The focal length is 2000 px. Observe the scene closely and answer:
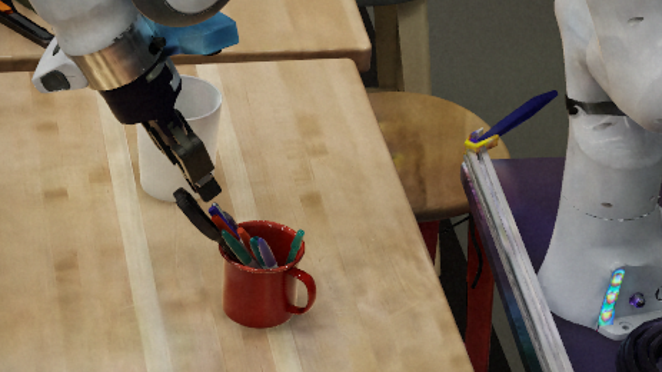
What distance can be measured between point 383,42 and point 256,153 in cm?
157.8

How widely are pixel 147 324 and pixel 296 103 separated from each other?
480mm

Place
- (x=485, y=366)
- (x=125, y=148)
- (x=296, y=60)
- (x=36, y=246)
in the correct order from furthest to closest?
(x=485, y=366)
(x=296, y=60)
(x=125, y=148)
(x=36, y=246)

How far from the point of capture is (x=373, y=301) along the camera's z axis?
2148mm

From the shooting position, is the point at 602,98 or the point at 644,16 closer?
the point at 644,16

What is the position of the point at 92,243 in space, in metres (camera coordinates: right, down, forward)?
(-0.263, 0.064, 2.202)

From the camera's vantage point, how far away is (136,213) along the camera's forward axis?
2.255 m

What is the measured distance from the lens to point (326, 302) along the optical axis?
214.1 cm

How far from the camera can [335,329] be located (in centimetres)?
210.3

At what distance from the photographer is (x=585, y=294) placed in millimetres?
2266

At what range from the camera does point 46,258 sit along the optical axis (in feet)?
7.134

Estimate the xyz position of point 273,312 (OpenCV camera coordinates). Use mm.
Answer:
(-60, 132, 2083)

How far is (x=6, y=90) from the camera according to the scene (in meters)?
2.455

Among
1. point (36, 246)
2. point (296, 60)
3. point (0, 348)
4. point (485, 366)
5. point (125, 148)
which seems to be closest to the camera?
point (0, 348)

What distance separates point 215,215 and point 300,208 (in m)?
0.272

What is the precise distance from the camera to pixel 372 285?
2.172 m

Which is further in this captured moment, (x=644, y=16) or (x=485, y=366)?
(x=485, y=366)

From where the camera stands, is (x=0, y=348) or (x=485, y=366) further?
(x=485, y=366)

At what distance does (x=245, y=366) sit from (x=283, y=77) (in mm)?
580

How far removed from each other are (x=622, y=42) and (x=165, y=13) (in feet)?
1.747

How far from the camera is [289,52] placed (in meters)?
2.582

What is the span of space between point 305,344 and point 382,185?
0.317 metres

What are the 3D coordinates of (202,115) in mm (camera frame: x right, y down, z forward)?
(-148, -81, 2300)
